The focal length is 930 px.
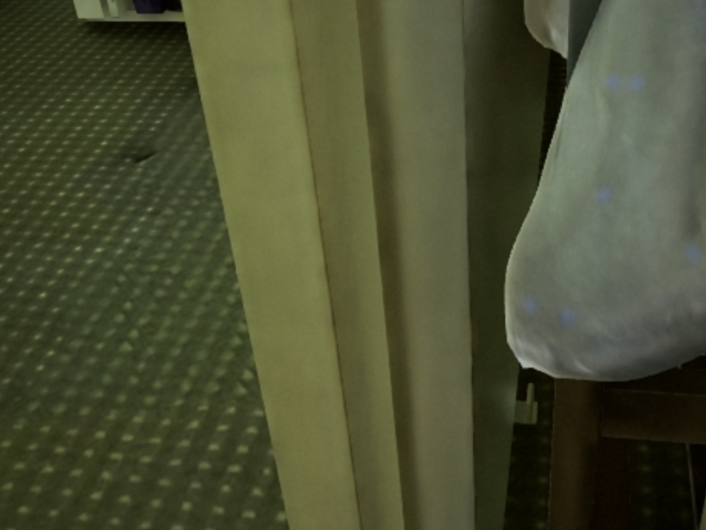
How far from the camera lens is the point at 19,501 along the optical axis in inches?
29.44

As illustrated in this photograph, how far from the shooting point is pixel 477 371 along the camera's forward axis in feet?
1.274

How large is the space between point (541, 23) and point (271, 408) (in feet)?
0.586

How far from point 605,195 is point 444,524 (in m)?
0.249

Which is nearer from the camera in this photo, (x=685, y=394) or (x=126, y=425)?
(x=685, y=394)

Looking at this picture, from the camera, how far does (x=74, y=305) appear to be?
944 mm

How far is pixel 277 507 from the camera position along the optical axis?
71.6cm

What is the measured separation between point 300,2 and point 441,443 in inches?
7.96

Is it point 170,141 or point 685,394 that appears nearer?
point 685,394

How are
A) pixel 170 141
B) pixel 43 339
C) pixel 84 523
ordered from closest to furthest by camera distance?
pixel 84 523 < pixel 43 339 < pixel 170 141

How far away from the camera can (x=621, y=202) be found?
214 mm

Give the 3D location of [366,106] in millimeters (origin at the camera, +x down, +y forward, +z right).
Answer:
(-52, 305, 5)

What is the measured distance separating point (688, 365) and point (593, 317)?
39.2 centimetres

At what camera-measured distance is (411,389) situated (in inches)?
14.97

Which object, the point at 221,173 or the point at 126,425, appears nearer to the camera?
the point at 221,173

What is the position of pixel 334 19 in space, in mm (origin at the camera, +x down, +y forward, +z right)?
(-83, 313, -6)

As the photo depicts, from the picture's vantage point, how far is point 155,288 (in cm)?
95.3

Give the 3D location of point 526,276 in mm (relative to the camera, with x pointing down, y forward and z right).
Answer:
(3, 260, 49)

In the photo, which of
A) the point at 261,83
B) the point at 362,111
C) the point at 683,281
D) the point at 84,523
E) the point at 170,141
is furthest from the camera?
the point at 170,141

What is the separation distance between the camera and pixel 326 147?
1.027ft

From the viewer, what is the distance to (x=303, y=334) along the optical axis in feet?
1.127

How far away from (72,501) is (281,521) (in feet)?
0.549

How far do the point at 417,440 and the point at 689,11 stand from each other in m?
0.243
